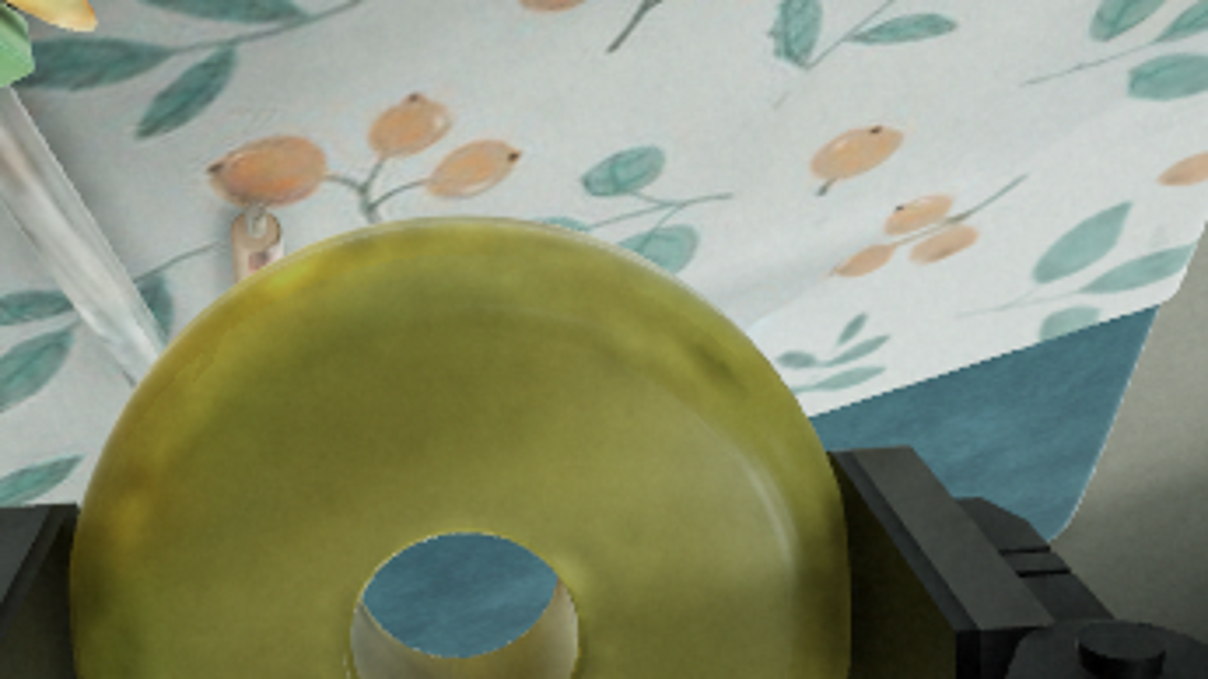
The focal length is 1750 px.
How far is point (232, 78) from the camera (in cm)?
36.6
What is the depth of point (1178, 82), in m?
0.469
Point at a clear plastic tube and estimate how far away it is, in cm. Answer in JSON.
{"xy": [92, 257], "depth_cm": 38.7}
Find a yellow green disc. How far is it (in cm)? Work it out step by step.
Pixel: (264, 435)
Edge pixels: (80, 505), (842, 505)
Span in pixels = 842 - 80 = 762 px
Real span ≈ 6.1 cm
Distance from the camera = focal length × real span / span in pixels = 1750 × 6.1 / 762 = 14.0 cm
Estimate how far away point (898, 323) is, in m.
0.560
